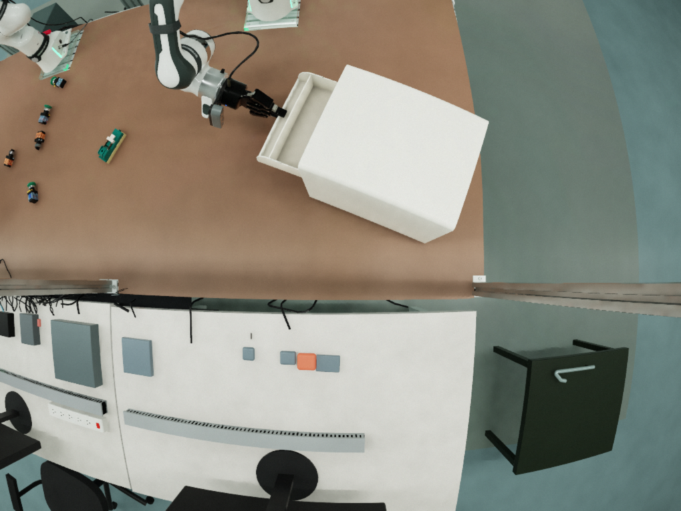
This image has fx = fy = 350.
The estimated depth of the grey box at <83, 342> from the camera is 37.5 inches.
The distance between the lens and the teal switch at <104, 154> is 39.0 inches.
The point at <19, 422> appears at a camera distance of 38.1 inches.
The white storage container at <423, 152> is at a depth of 28.6 inches.
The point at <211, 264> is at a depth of 39.6 inches.
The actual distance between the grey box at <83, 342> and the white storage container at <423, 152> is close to 47.0 inches.
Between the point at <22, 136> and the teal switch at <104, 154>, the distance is 24.6 inches.
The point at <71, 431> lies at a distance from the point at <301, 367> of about 39.8 inches.
